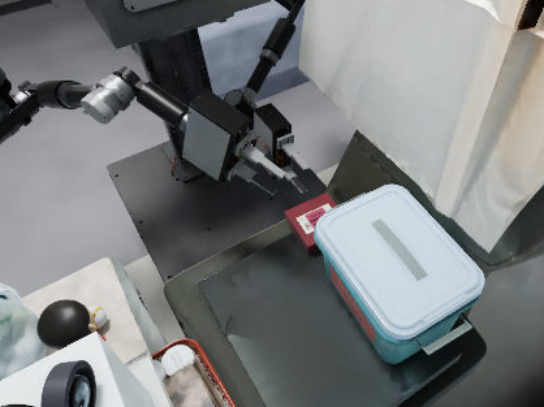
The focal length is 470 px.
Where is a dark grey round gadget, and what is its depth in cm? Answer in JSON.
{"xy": [63, 381], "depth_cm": 38.8}
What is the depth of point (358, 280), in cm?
76.9
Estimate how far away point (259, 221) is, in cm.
128.1
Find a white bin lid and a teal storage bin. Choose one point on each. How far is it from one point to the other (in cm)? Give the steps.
White bin lid: pixel (401, 263), depth: about 78.8 cm
Teal storage bin: pixel (381, 343), depth: about 79.5 cm
Offset across the image: about 14.0 cm
Depth offset = 79.5 - 78.8 = 0.7 cm
Total distance = sqrt(offset across the image^2 + depth offset^2) = sqrt(14.0^2 + 0.7^2) = 14.0 cm
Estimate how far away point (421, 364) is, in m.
0.846
